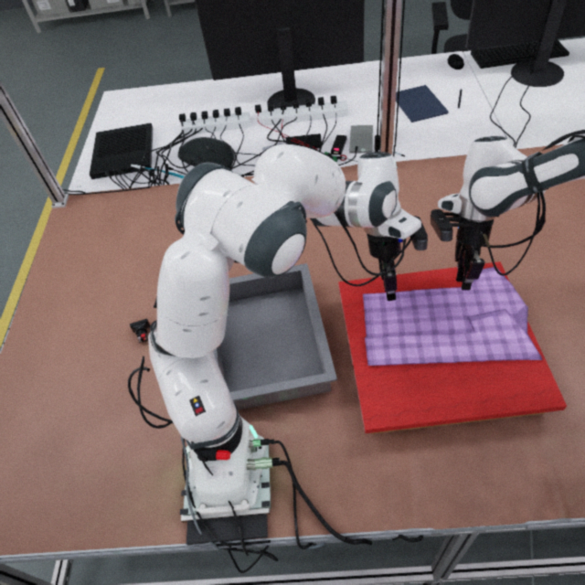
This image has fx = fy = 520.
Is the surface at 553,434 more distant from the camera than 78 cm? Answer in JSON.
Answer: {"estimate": true}
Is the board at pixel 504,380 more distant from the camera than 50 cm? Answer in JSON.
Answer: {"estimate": true}
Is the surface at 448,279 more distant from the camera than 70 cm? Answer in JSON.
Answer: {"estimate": true}
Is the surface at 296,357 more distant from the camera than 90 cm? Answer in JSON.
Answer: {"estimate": true}
